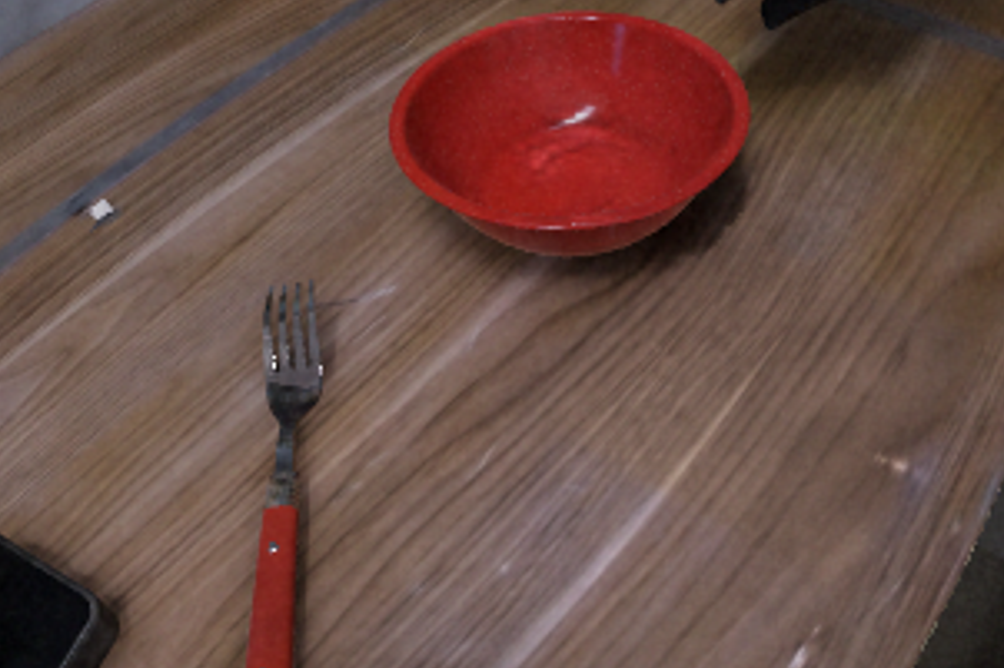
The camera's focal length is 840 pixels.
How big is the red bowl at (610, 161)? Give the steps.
Actual size ≈ 15.5 cm
Edge pixels: (389, 132), (748, 132)
Apparent size = 748 - 389 = 359 px
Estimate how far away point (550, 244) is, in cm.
34.2
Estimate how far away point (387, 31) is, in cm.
55.3
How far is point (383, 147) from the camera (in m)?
0.459
